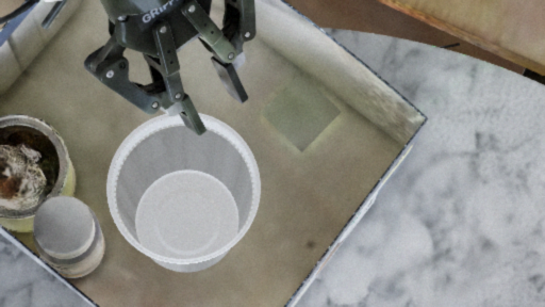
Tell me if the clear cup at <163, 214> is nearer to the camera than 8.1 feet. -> Yep
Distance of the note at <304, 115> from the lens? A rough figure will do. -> About 5 feet from the camera.
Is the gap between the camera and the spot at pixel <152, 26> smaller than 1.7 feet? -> Nope
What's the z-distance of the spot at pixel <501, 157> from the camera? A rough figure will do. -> 5 feet, roughly.
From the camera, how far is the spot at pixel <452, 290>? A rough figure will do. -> 4 feet.
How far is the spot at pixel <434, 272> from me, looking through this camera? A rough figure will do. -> I'd estimate 5 feet.
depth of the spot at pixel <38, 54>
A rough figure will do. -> Roughly 5 feet.
